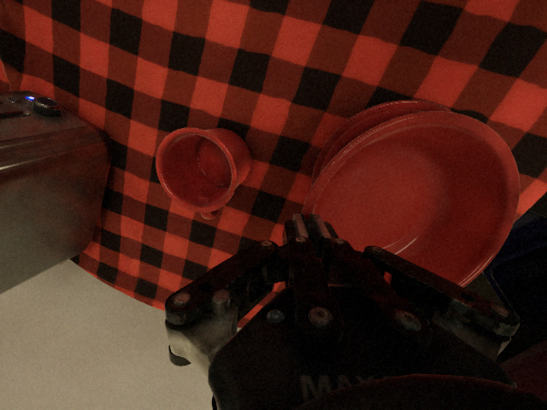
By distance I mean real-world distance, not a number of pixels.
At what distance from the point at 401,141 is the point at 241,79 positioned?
197 mm

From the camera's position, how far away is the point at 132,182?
14.57 inches

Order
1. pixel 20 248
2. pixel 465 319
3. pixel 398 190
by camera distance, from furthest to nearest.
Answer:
pixel 465 319 → pixel 20 248 → pixel 398 190

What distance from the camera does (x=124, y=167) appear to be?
36.4 cm

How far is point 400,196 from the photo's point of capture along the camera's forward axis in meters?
0.219

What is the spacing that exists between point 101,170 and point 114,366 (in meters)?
0.360

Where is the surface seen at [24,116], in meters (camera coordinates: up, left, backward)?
(0.102, 0.288, -0.278)

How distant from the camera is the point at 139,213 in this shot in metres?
0.391

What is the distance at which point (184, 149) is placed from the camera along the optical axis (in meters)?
0.295

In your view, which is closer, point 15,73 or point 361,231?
point 361,231

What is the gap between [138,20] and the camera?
286 mm

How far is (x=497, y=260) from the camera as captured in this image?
665mm

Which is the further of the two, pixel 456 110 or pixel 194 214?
pixel 194 214

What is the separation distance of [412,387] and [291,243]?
0.284 ft

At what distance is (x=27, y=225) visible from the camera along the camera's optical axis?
27.1 centimetres

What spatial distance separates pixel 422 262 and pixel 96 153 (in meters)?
0.403

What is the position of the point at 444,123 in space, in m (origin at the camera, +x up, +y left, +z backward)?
(0.050, -0.105, -0.148)
